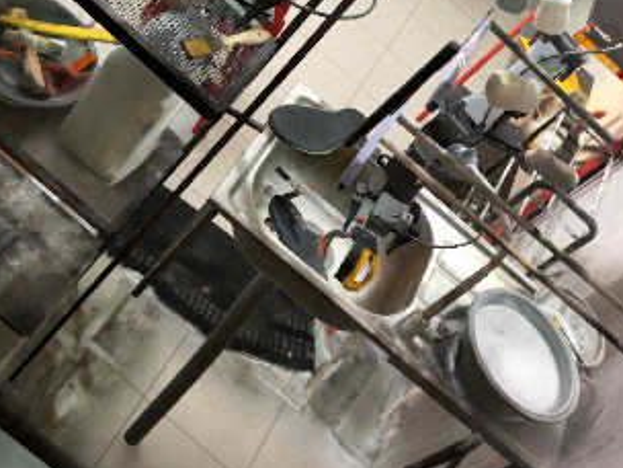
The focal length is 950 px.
The large grey pot near 507,374 and the point at 359,220 sit about 40 cm from each other.
The large grey pot near 507,374 lies at roughly 157 cm from the camera.
From the lens, the point at 191,206 is about 249 cm away.
A straight line from the point at 488,333 to the point at 451,50 would be 65 cm long.
Of the two, the point at 488,333 and the point at 451,50, the one nearest the camera is the point at 451,50.
